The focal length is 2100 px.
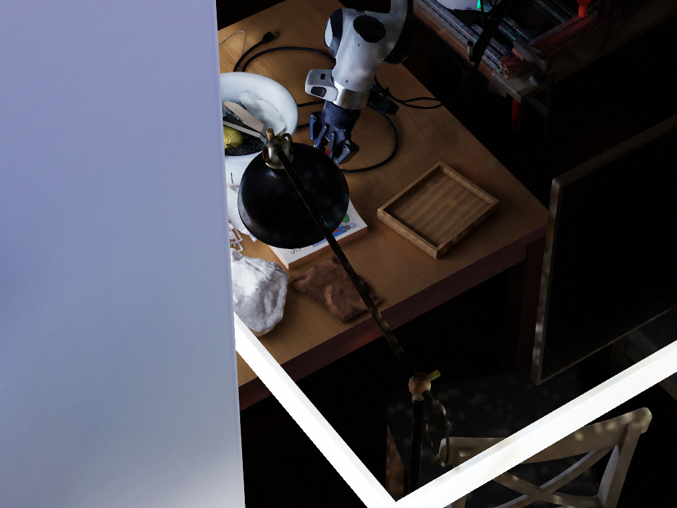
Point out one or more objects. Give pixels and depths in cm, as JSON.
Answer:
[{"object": "floor lamp", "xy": [273, 195], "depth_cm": 377.4}, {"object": "wooden tray wall", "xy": [459, 179], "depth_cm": 453.4}]

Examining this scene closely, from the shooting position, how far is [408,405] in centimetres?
446.5

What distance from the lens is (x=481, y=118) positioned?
225.25 inches

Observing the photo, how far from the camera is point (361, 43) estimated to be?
4.13 metres

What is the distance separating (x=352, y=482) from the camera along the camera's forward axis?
11.364 ft

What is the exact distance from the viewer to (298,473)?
195.01 inches

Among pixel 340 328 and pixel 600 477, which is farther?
pixel 600 477

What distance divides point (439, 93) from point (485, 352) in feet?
2.20

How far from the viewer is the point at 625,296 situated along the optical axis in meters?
3.36

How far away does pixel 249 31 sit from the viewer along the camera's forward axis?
4864mm

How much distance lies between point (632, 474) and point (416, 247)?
3.002 feet

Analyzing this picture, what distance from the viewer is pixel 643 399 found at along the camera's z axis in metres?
5.10

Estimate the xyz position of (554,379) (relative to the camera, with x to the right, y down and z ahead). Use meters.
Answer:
(0.465, 0.269, 4.509)

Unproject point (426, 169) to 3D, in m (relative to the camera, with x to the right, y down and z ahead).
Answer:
(0.192, -0.184, 4.580)

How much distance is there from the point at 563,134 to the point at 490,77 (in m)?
1.02

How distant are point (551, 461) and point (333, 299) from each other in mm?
567

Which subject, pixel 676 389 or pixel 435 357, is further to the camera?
pixel 435 357

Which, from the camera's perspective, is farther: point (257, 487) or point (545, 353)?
point (257, 487)
